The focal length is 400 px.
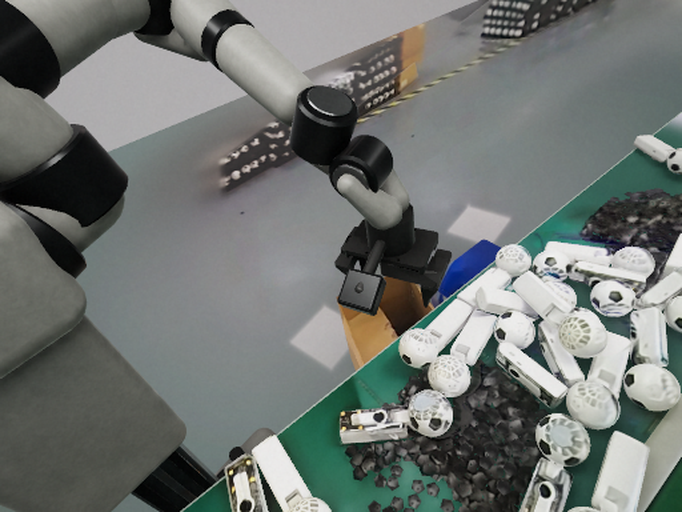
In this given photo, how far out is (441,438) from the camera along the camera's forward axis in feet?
1.913

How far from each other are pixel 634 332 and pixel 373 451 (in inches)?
17.82

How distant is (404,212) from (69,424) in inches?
16.57

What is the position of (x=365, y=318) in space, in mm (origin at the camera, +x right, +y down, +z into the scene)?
(89, 224, 1440)

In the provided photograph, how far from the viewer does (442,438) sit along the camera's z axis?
58.2 centimetres

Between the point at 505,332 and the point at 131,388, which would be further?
the point at 505,332

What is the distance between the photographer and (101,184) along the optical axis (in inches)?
14.23

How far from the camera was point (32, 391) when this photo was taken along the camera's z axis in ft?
1.224

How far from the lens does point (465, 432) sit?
0.583m

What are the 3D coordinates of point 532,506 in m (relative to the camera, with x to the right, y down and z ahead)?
(0.234, 0.305, 0.486)

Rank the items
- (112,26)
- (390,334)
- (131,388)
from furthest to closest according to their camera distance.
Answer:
1. (390,334)
2. (131,388)
3. (112,26)

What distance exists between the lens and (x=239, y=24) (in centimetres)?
43.4

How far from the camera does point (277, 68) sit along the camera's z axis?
1.348 feet

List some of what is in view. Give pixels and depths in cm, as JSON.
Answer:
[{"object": "white patterned ball", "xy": [600, 399], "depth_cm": 53.1}]

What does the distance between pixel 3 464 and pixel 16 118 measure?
320 millimetres

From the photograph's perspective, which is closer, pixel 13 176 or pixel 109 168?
pixel 13 176

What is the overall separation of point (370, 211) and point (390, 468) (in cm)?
38.1

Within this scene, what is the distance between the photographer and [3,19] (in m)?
0.305
